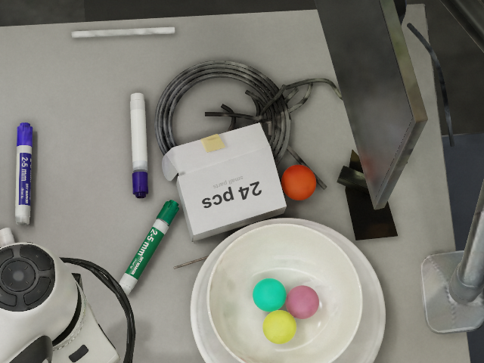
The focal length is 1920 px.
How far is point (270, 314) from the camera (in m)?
2.207
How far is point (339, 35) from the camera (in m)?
2.072
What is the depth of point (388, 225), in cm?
229.0
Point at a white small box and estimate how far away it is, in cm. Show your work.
Position in the image: (237, 166)
Opposite edges: (179, 195), (275, 165)
Size in pixels = sqrt((275 - 179)^2 + (195 - 165)^2) = 101 px
Real size: about 12.0 cm
Distance from the camera = focal length * real size / size in pixels = 1920 * 12.0 / 101 = 228.1 cm
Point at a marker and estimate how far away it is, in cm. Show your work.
Position in the image: (22, 179)
Opposite edges: (22, 225), (24, 145)
Size in pixels = sqrt((24 - 22)^2 + (225 - 145)^2) = 80 px
Real size: about 9.6 cm
Distance from the camera = focal length * real size / size in pixels = 1920 * 9.6 / 80 = 230.4 cm
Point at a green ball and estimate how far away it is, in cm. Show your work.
Position in the image: (266, 298)
Opposite edges: (252, 295), (286, 295)
Size in pixels = 286 - 252 = 34 px
Real size: about 3.9 cm
Distance from the camera = focal length * real size / size in pixels = 1920 * 3.9 / 34 = 220.2 cm
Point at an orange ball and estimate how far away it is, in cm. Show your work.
Position in the image: (299, 178)
Opposite edges: (298, 164), (298, 200)
Size in pixels = 200 - 164 = 36 px
Real size: about 4.3 cm
Distance from the camera = focal length * real size / size in pixels = 1920 * 4.3 / 36 = 229.3 cm
